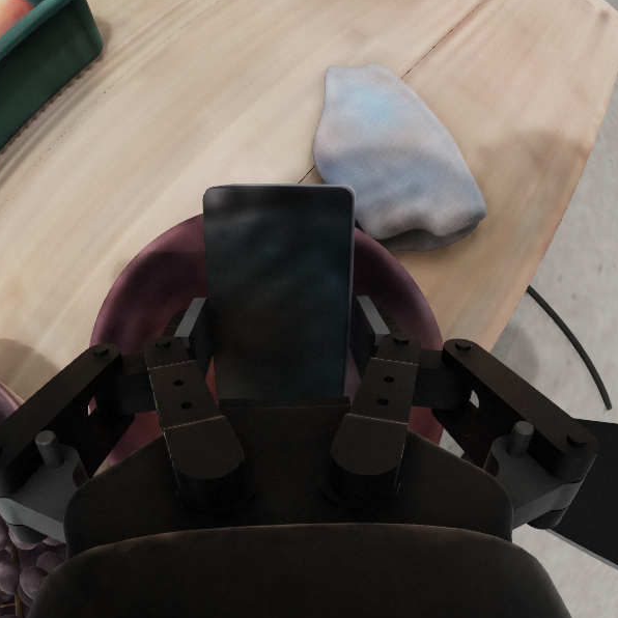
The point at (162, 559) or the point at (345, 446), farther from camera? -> The point at (345, 446).
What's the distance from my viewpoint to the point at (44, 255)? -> 204 millimeters.
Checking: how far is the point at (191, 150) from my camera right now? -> 218 millimeters.
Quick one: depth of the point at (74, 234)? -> 207 millimeters.
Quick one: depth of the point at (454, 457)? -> 72 millimeters.
